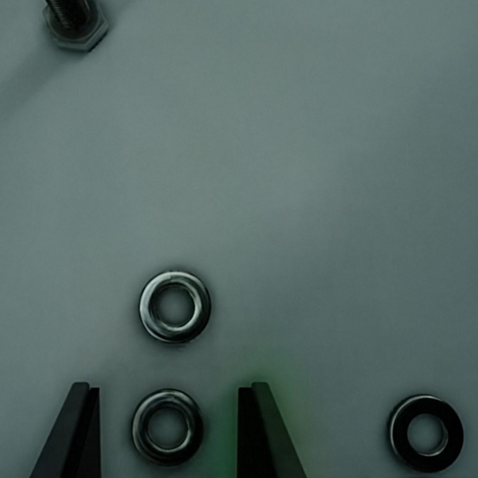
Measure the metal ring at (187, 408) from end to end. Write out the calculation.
True size: about 2.0 cm
Endpoints: (167, 388), (167, 466)
Size in the image = 466 - 388 = 78 px
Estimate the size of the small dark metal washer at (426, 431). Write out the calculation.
True size: about 2.0 cm
Endpoints: (399, 459), (451, 407)
Size in the image = sqrt((451 - 399)^2 + (459 - 407)^2) = 74 px
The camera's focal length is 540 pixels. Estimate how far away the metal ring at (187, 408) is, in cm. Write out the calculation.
Depth = focal length * true size / size in the image = 540 * 2.0 / 78 = 13.8 cm
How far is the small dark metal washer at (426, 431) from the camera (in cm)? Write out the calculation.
Depth = focal length * true size / size in the image = 540 * 2.0 / 74 = 14.6 cm
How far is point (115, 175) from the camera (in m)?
0.153
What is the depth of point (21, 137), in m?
0.154
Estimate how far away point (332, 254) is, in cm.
15.1
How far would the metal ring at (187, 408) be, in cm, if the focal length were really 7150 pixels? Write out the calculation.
Depth = focal length * true size / size in the image = 7150 * 2.0 / 78 = 183.3 cm
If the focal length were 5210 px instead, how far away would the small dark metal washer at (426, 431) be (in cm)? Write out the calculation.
Depth = focal length * true size / size in the image = 5210 * 2.0 / 74 = 140.8 cm
